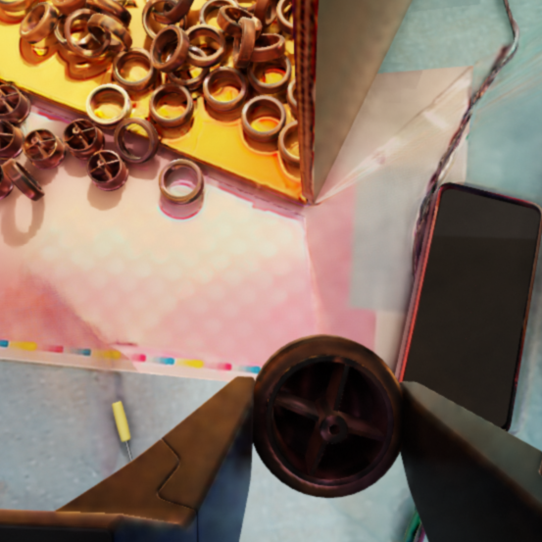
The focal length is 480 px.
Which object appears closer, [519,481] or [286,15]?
[519,481]

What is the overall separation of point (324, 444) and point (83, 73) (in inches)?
14.33

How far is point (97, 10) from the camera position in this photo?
36.2 centimetres

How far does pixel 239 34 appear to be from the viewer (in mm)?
339

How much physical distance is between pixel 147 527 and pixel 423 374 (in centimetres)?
30.3

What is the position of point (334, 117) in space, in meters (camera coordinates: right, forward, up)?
(0.036, 0.272, 0.087)

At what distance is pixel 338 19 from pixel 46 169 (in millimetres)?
264

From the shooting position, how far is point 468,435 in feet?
0.254

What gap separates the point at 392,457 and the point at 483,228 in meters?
0.275

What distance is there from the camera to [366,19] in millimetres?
230

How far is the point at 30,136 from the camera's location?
1.162ft

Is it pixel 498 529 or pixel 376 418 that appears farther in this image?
pixel 376 418

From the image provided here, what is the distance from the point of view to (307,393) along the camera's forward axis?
10.9 centimetres

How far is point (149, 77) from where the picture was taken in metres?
0.356

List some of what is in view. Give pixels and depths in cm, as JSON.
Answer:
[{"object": "spoked hub", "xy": [320, 418], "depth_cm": 9.3}, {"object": "phone", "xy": [482, 288], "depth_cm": 32.9}, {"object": "ring", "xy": [93, 94], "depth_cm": 35.3}]

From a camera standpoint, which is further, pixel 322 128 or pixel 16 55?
pixel 16 55

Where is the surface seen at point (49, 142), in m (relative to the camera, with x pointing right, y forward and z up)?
(-0.164, 0.351, 0.095)

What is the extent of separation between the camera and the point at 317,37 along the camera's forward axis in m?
0.166
